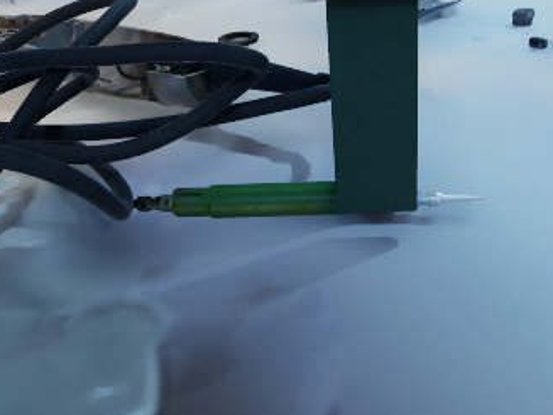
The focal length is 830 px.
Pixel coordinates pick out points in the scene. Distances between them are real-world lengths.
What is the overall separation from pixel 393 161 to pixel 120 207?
7.5cm

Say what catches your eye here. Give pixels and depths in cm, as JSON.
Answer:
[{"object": "green screwdriver", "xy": [306, 195], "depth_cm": 25.5}]

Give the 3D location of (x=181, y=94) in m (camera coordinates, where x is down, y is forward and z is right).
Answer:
(-0.044, 0.330, -0.036)

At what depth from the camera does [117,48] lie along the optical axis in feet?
0.74

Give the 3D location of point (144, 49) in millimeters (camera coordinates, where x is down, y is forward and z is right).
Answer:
(-41, 224, -34)

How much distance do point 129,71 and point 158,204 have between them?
0.15m

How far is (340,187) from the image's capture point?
0.24m

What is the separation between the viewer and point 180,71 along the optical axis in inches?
14.07

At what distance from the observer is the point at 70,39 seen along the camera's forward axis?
1.388 feet

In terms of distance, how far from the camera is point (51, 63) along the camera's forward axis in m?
0.24

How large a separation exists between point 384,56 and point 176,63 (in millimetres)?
156

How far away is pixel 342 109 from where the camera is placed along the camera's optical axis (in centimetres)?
22.6

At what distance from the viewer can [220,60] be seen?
22.7 centimetres

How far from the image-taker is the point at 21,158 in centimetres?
18.6
